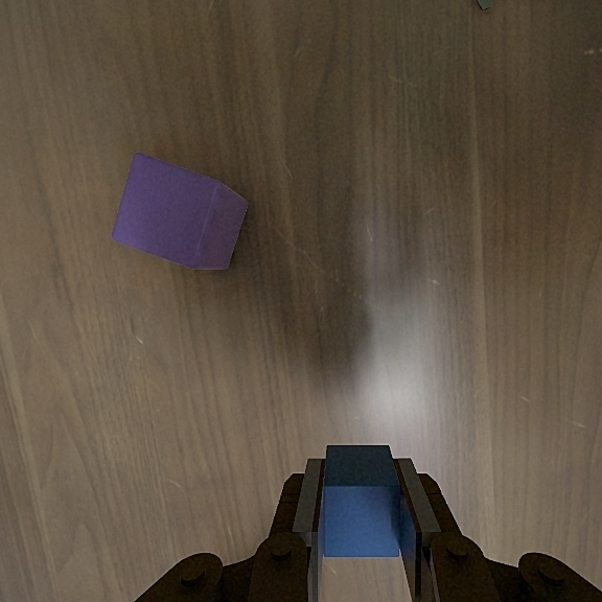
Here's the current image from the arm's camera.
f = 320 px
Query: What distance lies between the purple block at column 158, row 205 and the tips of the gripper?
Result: 5.7 inches
